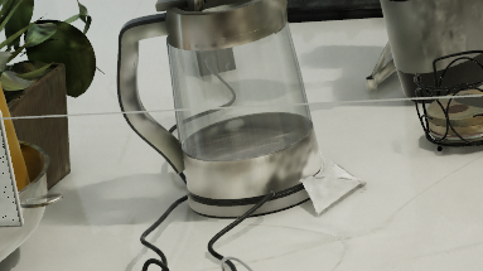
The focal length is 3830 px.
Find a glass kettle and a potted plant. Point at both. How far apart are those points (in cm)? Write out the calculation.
Glass kettle: at (244, 67), depth ≈ 422.8 cm
Potted plant: at (44, 76), depth ≈ 446.8 cm
Gap in the image plane ≈ 21.7 cm
Depth gap = 446.8 − 422.8 = 24.0 cm
Total distance = √(gap in the image plane² + depth gap²) = √(21.7² + 24.0²) = 32.4 cm
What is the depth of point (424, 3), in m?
4.459
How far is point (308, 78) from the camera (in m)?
4.695
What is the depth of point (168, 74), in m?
4.819
